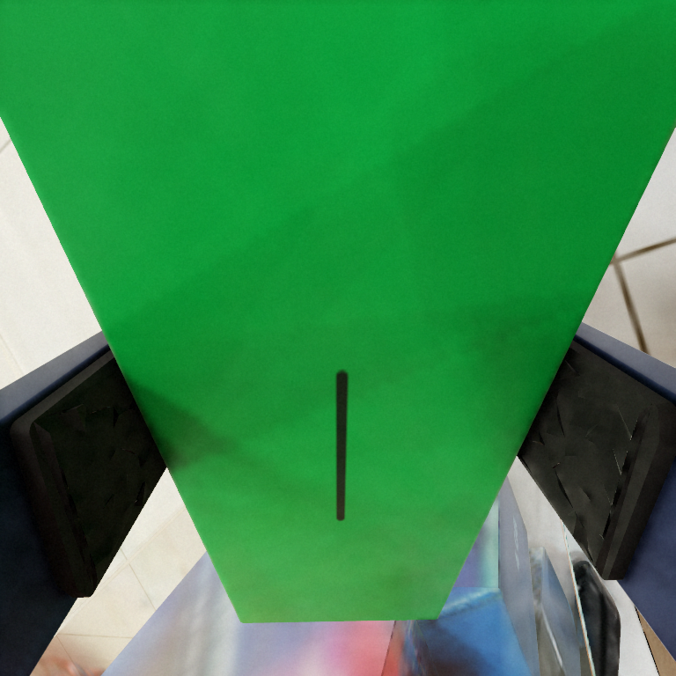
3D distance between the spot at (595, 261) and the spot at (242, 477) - 6.3 centimetres.
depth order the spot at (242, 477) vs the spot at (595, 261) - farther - The spot at (242, 477).
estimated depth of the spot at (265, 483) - 7.3 centimetres.
